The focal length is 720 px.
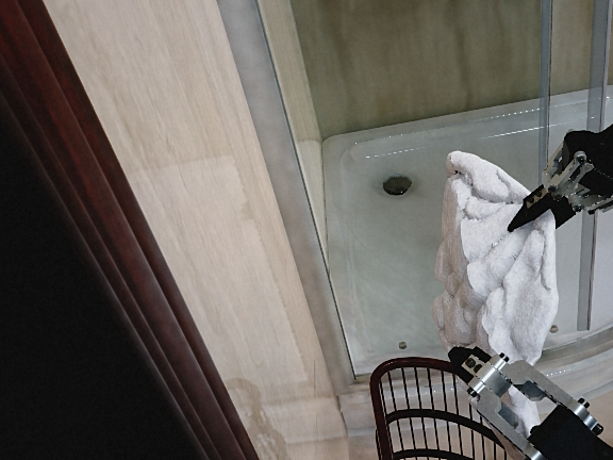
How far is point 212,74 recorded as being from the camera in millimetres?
773

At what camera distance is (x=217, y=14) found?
0.856 metres

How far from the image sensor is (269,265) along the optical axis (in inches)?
36.84

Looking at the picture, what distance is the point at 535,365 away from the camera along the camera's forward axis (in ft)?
4.526

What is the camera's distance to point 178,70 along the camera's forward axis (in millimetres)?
635

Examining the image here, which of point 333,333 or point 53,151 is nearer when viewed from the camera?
point 53,151

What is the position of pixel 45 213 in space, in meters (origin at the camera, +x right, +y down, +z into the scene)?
(-0.114, -0.007, 0.309)

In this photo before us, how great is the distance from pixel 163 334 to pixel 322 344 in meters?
0.920

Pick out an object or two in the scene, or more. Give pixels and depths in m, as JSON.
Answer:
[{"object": "reddish-brown basket", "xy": [411, 361], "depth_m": 1.154}]

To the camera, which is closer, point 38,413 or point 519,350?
point 38,413

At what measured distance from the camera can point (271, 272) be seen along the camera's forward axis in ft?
3.096

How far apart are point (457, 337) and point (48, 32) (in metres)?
0.614

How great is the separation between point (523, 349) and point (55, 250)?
1.585ft

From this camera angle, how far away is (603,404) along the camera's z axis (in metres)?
1.481

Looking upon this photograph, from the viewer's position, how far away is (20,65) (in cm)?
29.6

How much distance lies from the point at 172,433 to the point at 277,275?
0.555 m

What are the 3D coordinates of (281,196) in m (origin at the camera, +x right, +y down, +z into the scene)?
(-0.038, -0.050, 1.076)

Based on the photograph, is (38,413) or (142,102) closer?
(38,413)
